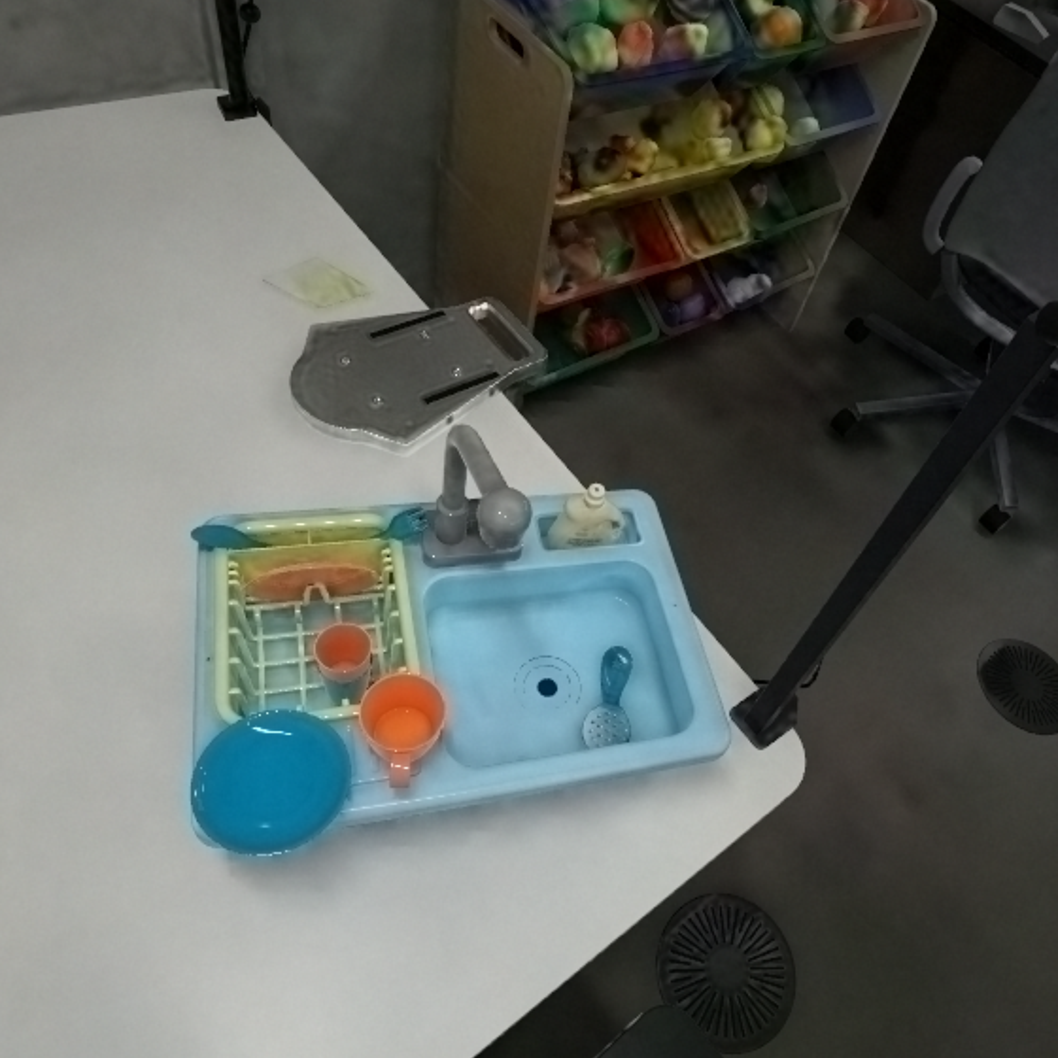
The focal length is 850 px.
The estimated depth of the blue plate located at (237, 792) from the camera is 56 cm.
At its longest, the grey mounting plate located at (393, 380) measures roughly 28 cm.
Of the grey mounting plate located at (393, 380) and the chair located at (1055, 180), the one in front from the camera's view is the grey mounting plate.
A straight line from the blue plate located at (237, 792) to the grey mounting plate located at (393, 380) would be 49 cm long.
